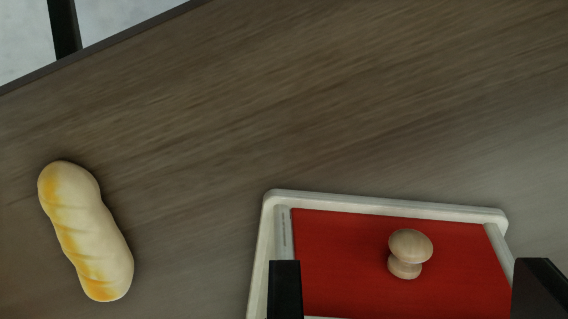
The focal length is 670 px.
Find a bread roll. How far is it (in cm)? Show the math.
Position in the image: (62, 187)
Endpoints: (60, 242), (112, 217)
Span in the image = √((112 − 60)² + (242 − 217)²) = 58 px
Physical span ≈ 3.2 cm
Distance from the camera = focal length × physical span ÷ span in the image = 670 × 3.2 ÷ 58 = 37.0 cm
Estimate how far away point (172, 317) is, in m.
0.447
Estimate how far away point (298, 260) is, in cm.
15.8
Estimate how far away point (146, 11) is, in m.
1.068
